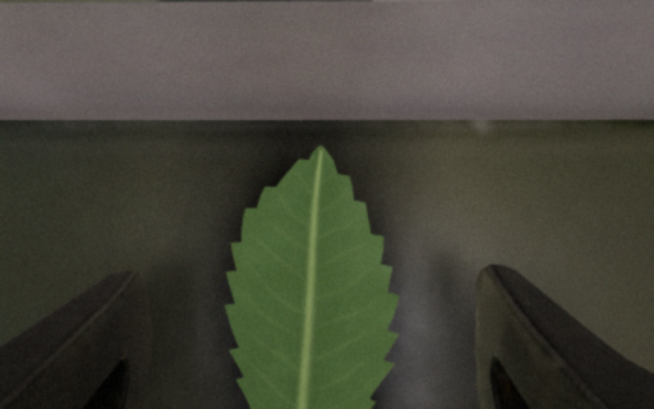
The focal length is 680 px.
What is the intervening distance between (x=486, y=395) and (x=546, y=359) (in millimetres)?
29

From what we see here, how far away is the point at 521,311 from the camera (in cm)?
9.1

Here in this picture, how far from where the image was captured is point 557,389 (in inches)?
2.94

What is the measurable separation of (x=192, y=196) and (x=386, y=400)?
0.210ft

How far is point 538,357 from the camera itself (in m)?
0.080

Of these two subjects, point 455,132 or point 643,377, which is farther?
point 455,132

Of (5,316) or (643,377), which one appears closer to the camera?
(643,377)

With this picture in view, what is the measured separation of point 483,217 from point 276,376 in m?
0.059

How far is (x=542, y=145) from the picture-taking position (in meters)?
0.159

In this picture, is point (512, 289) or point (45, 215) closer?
point (512, 289)

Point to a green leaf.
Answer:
(339,302)

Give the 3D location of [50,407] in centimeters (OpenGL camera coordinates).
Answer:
(-3.1, -2.2, -7.5)

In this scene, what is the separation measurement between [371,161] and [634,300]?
6.7 centimetres

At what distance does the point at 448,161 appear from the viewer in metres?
0.158

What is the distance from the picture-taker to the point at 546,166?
6.22 inches

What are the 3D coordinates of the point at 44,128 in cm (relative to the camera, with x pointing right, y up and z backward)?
(-6.7, 1.8, -16.0)

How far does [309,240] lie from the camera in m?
0.154

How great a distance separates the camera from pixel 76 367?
8.2cm
